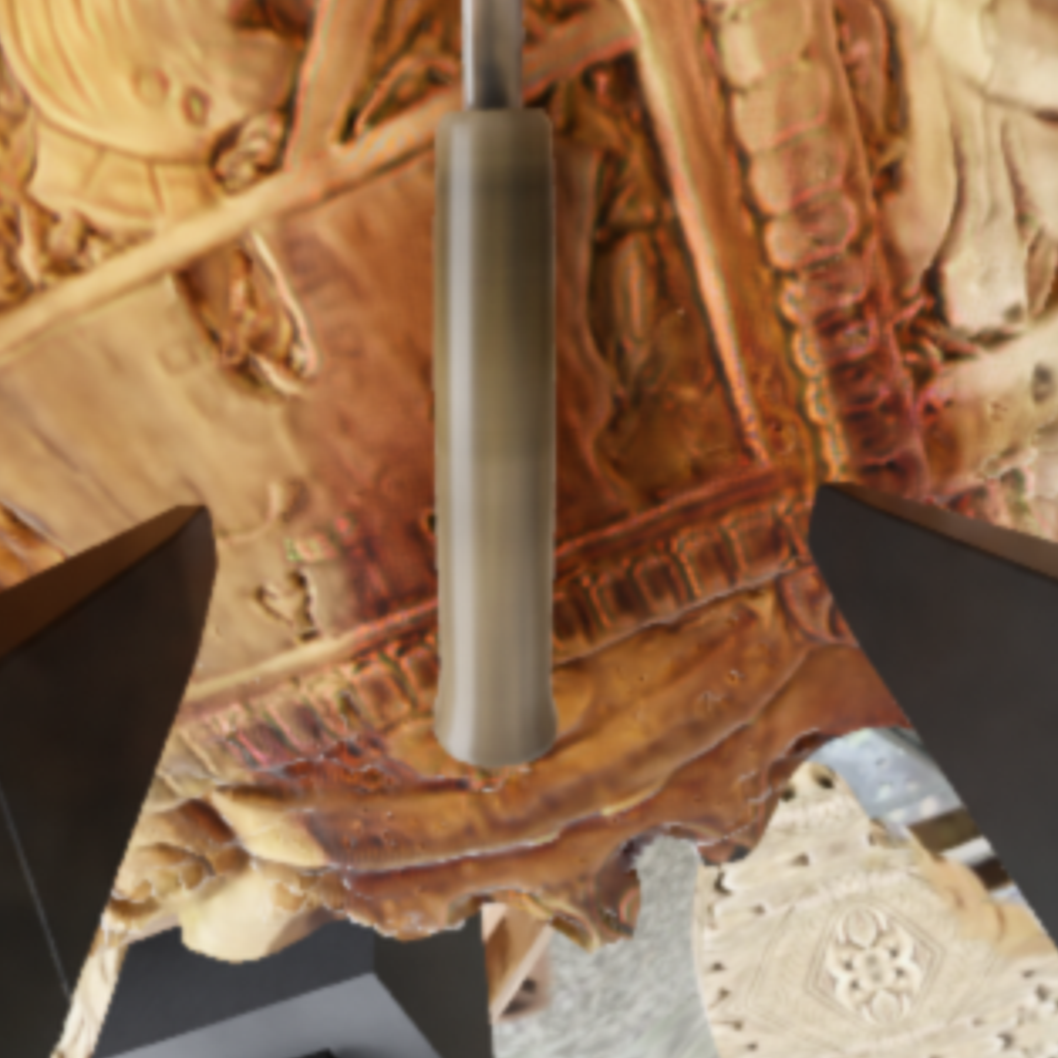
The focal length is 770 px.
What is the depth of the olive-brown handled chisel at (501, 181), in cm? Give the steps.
Real span ≈ 1.7 cm
Edge pixels: (435, 181), (551, 181)
Span in pixels = 551 - 435 = 116 px
Depth = focal length · real span / span in pixels = 770 · 1.7 / 116 = 11.3 cm
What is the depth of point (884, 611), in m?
0.095
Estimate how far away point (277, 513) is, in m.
0.148
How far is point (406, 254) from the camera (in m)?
0.128
